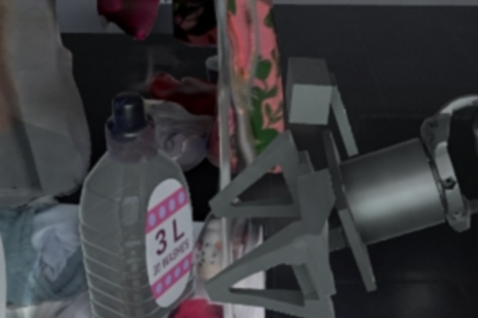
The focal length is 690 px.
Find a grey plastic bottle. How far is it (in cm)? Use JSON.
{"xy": [134, 232], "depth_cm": 79.0}
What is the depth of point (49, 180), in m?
0.862
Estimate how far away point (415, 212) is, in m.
0.430
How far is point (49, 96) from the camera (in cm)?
81.3
